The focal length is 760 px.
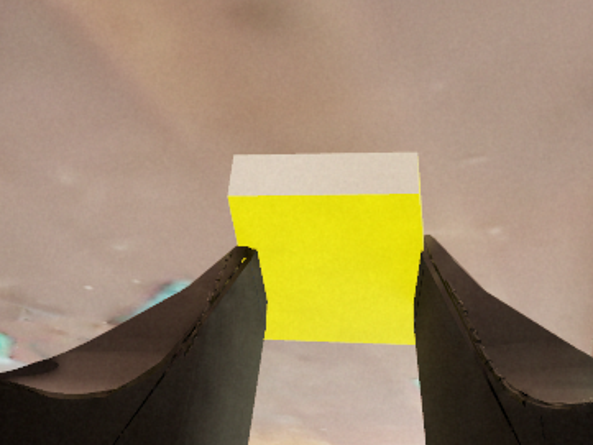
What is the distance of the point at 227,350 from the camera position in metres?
0.114

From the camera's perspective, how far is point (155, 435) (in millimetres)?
80

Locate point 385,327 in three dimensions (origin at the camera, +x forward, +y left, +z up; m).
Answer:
(0.158, -0.019, -0.022)

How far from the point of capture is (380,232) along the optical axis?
0.130 meters

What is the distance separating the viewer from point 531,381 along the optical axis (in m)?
0.073

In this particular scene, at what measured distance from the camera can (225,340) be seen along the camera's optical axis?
113mm

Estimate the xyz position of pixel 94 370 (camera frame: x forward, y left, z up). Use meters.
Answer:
(0.079, 0.021, -0.015)

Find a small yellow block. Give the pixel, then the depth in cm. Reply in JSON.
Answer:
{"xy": [330, 243], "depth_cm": 13.4}

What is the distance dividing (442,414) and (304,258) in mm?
41

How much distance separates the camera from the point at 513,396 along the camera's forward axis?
2.63 inches

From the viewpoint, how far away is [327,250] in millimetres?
136

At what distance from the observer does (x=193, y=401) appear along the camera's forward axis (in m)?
0.095
